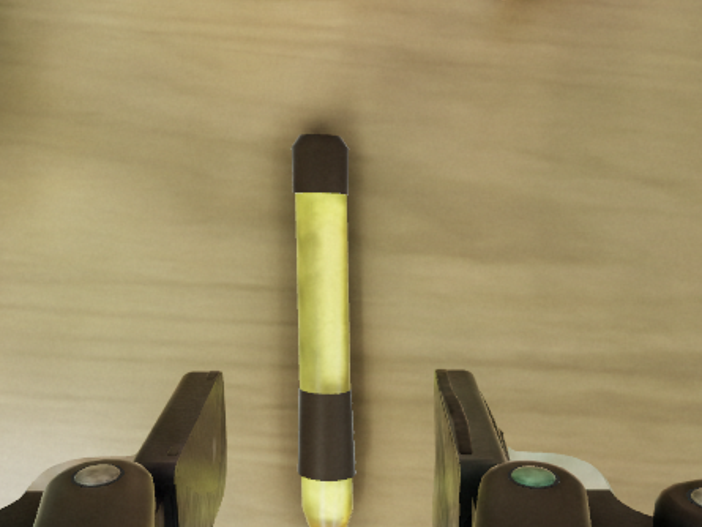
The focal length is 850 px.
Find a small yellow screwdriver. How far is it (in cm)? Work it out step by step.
Location: (322, 158)
Endpoints: (298, 388), (349, 387)
Size in pixels = sqrt((349 - 298)^2 + (388 - 387)^2) = 51 px
Actual size ≈ 1.2 cm
Distance = focal length * actual size / size in pixels = 850 * 1.2 / 51 = 20.0 cm
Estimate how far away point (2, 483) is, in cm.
21.0
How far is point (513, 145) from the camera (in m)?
0.20
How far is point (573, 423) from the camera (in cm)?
21.0
